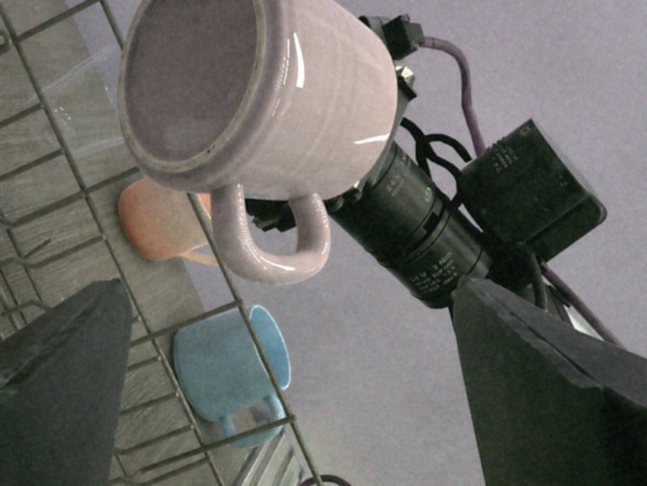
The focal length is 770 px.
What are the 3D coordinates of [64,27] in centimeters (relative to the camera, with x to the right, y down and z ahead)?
(-27.5, -22.9, 81.5)

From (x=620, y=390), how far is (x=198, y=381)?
0.68 meters

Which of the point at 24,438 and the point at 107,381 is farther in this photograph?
the point at 107,381

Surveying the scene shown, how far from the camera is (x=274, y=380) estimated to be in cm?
52.4

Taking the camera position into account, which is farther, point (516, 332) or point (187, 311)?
point (187, 311)

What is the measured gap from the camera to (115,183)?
0.79m

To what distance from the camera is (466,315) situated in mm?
142

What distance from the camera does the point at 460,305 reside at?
0.482 ft

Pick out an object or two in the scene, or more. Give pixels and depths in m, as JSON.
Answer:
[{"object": "grey wire dish rack", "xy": [104, 236], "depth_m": 0.457}, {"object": "mauve cup", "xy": [316, 122], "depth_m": 0.304}]

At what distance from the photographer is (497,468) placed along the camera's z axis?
4.98 inches

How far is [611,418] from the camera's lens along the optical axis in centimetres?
8.5

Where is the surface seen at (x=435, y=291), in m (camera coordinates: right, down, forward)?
(0.067, 0.029, 0.454)

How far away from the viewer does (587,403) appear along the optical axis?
3.40 inches

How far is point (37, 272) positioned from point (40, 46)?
10.41 inches

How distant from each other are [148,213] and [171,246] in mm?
41

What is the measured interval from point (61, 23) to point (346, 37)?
592mm

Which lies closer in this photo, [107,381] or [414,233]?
[107,381]

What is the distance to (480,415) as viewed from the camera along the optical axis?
0.14m
